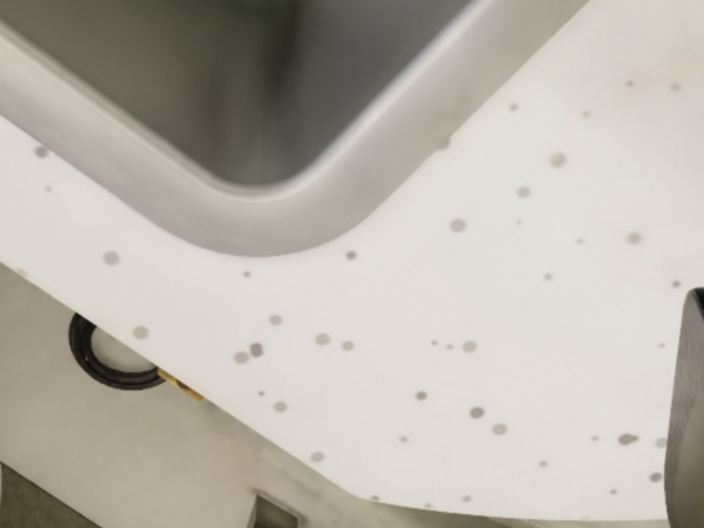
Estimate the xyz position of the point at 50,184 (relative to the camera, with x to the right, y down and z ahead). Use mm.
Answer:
(-55, -15, 265)

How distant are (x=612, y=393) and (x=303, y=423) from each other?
0.206ft

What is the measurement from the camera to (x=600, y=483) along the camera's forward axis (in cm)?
30.6

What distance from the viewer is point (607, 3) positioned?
0.248m

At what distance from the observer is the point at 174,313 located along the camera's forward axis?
28.0 centimetres

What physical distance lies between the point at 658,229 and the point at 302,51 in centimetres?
8.0

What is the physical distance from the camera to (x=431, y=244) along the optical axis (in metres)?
0.273

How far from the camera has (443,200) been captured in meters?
0.268

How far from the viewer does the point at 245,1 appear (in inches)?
12.49

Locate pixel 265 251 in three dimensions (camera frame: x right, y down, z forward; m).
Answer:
(-0.016, -0.002, 0.273)

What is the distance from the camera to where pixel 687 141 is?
26.3 cm

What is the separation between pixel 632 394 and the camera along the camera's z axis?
0.293m

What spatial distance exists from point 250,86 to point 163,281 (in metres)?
0.045

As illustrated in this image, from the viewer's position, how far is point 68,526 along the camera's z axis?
1.058m

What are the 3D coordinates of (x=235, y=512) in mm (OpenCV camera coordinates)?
(-85, 181, 1059)

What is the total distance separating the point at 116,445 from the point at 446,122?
801mm
